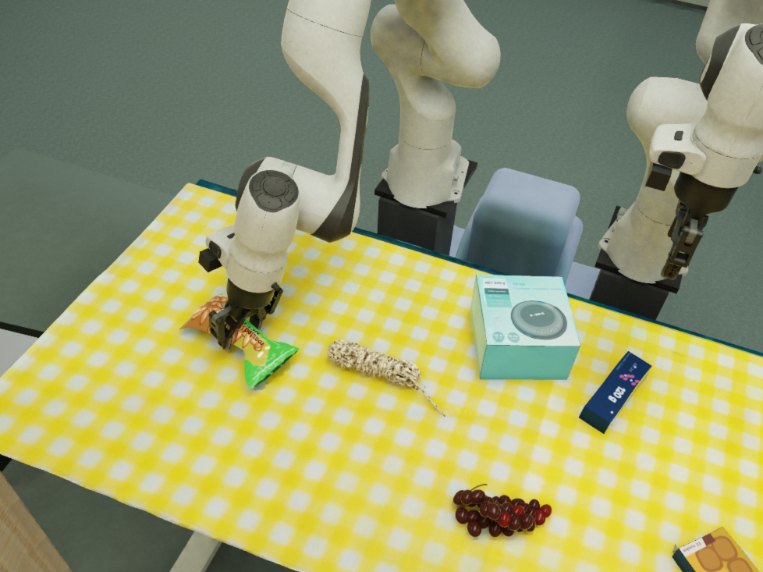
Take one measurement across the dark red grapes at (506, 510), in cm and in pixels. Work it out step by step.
Physical span ≈ 14.4 cm
Endpoints: (456, 509), (551, 512)
Apparent span = √((551 − 456)² + (512 − 509)²) = 95 px
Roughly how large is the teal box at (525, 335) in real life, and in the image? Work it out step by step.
Physical span ≈ 18.7 cm
Endpoints: (525, 276), (525, 380)
Apparent span = 380 − 276 = 104 px
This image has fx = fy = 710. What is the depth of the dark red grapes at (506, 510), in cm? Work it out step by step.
Distance = focal length × physical span ÷ apparent span = 710 × 14.4 ÷ 95 = 107.6 cm
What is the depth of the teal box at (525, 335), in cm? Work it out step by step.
Distance = focal length × physical span ÷ apparent span = 710 × 18.7 ÷ 104 = 127.7 cm
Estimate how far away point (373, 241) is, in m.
1.456
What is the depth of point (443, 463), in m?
1.125
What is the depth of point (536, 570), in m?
1.019
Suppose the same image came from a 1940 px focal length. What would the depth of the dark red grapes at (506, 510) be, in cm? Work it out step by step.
Distance = focal length × physical span ÷ apparent span = 1940 × 14.4 ÷ 95 = 294.1 cm
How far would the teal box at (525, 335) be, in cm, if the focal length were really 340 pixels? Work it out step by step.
Distance = focal length × physical span ÷ apparent span = 340 × 18.7 ÷ 104 = 61.1 cm
